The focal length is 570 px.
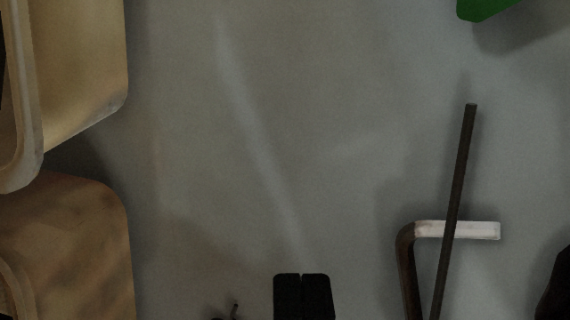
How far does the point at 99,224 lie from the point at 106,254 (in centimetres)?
2.0

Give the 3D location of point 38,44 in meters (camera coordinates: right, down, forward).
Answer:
(-0.100, -0.047, 0.229)

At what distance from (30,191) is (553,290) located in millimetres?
267

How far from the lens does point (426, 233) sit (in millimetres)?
267

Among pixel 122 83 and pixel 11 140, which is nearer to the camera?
pixel 11 140

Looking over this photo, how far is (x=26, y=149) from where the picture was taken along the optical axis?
227 mm

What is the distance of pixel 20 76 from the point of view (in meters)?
0.22

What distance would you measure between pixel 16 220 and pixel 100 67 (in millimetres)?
85

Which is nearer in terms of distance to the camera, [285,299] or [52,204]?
[285,299]

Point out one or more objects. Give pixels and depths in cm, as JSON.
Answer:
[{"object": "dark hex key", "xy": [435, 308], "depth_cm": 27.3}, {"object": "large brown hex key", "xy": [402, 244], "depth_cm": 27.3}]

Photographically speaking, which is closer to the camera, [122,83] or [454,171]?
[454,171]

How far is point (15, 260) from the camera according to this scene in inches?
9.55

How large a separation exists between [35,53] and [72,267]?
0.11 meters

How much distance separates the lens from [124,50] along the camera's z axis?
0.29 m

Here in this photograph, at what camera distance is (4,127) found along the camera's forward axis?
11.28 inches

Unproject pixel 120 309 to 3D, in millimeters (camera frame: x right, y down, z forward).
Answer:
(-98, 89, 336)

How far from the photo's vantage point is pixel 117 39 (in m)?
0.28

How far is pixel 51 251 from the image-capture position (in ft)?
0.89
